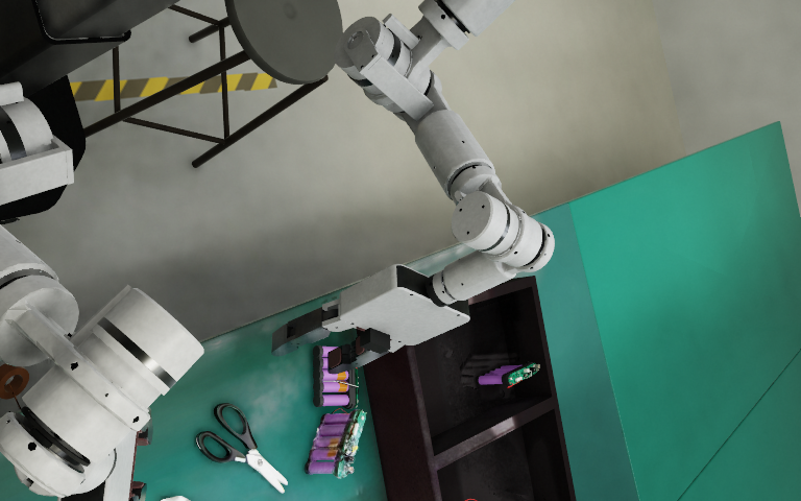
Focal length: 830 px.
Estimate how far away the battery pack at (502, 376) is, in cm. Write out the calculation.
Real size ≈ 13.1 cm
Endpoints: (475, 381), (536, 371)
Size in pixels = √((536 − 475)² + (381 − 371)²) = 62 px
Distance = focal length × real size ÷ size in pixels = 830 × 13.1 ÷ 62 = 175.4 cm
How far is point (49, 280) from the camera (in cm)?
58.6
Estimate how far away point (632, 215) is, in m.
2.466
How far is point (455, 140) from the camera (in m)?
1.098
